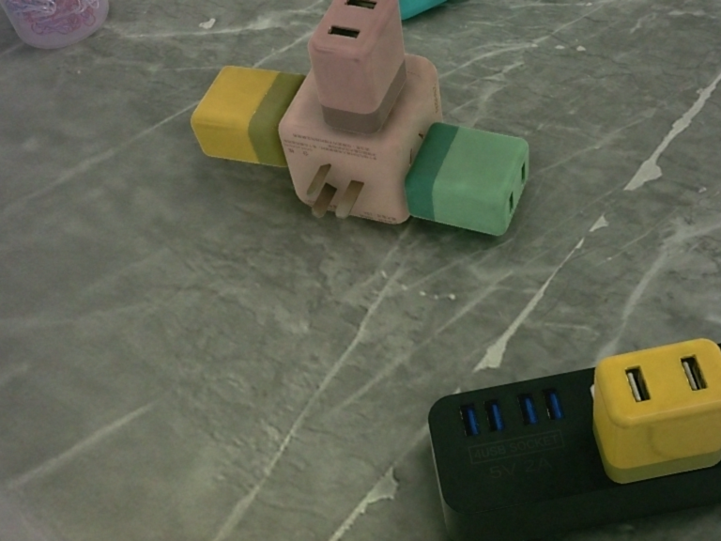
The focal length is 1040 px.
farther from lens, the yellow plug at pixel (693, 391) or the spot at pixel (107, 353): the spot at pixel (107, 353)
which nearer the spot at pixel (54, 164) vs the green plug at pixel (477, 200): the green plug at pixel (477, 200)
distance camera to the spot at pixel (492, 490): 362 millimeters
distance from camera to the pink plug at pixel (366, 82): 411 millimeters
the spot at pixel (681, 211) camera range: 462 millimeters
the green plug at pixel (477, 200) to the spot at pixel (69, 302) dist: 193 millimeters
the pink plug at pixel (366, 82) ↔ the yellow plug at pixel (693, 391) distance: 176 millimeters
